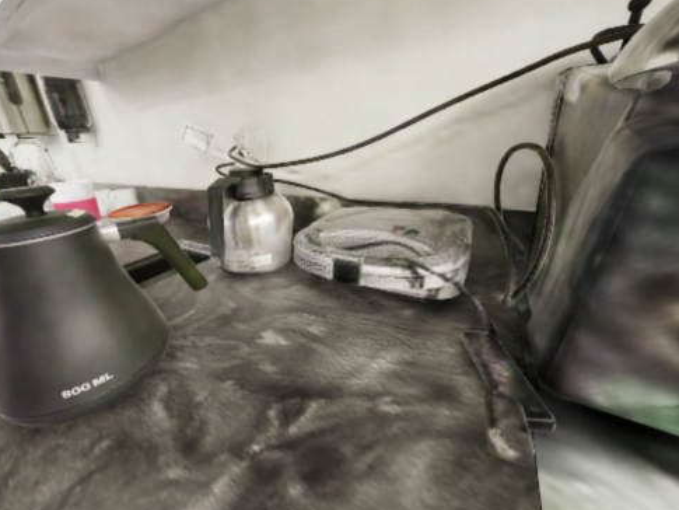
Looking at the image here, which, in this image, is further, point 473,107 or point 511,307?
point 473,107

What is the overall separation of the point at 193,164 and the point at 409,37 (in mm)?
638

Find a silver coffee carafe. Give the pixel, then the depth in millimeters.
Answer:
[234, 203], 418 millimeters

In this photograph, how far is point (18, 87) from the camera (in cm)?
92.6

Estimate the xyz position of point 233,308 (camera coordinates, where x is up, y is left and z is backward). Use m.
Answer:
(-0.076, 0.159, -0.364)

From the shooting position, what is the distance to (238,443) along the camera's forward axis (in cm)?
20.3

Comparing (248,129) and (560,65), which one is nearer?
(560,65)

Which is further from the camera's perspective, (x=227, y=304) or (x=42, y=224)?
(x=227, y=304)

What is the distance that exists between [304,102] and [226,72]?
0.769ft

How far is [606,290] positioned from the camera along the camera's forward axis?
221 millimetres

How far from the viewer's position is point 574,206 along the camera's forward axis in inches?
12.67

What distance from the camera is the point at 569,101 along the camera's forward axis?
363 mm

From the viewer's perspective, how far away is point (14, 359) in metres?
0.176

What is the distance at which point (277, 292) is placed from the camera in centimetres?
40.9

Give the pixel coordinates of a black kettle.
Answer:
[91, 327]

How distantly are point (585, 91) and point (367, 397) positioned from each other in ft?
1.267

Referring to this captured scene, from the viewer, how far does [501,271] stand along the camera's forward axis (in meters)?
0.487

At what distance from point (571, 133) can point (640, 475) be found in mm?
316

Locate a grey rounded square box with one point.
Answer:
[392, 240]

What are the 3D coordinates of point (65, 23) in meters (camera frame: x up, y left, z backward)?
(0.537, 0.642, -0.511)
